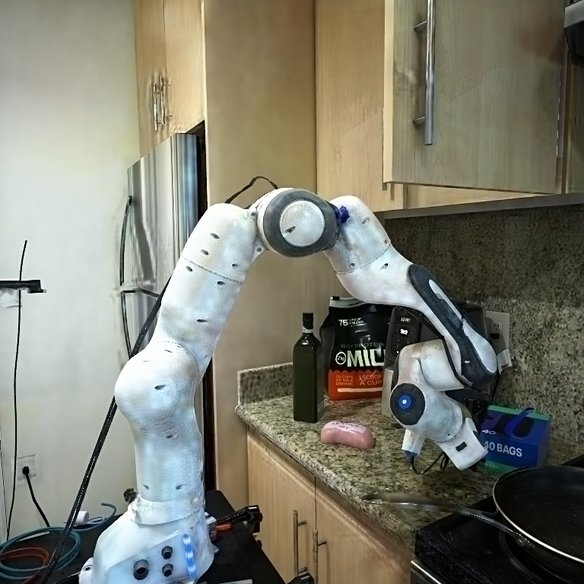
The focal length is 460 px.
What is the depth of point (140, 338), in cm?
84.6
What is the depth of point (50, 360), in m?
2.025
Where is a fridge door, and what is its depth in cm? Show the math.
Location: (154, 258)
Edges: (155, 293), (169, 136)
Span in the image = √((169 - 155)² + (293 - 136)²) = 158 px
Physical span ≈ 53.8 cm
Distance from the camera = focal length × physical span / span in the image = 460 × 53.8 / 158 = 156.6 cm
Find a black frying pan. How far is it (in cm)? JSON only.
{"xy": [557, 538], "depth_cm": 67.7}
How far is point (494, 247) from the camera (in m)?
1.309
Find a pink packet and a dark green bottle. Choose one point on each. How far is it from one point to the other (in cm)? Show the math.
Pink packet: at (360, 439), depth ≈ 112.8 cm
Dark green bottle: at (303, 407), depth ≈ 129.5 cm
Difference across the image ≈ 13.9 cm
Depth difference = 129.5 - 112.8 = 16.7 cm
Straight-line distance = √(difference across the image² + depth difference²) = √(13.9² + 16.7²) = 21.7 cm
